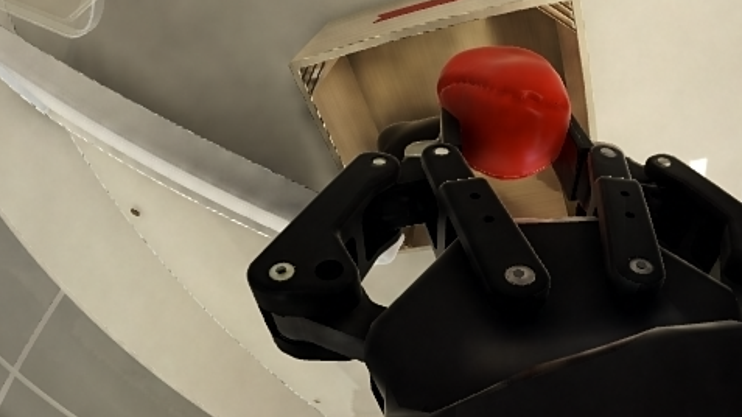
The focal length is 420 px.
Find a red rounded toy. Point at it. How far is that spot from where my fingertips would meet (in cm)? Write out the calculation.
Where the fingertips would meet: pixel (501, 126), depth ≈ 17.1 cm
Red rounded toy: pixel (520, 86), depth ≈ 13.0 cm
Forward = object depth − fingertip depth = 13.0 − 17.1 = -4.1 cm
Right of the fingertips ≈ 0.0 cm
Down from the fingertips ≈ -1.1 cm
Straight-line distance = √(forward² + right² + down²) = √((-4.1)² + 0.0² + (-1.1)²) = 4.2 cm
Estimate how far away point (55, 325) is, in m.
0.25
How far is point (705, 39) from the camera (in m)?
0.22
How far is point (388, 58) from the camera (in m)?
0.24
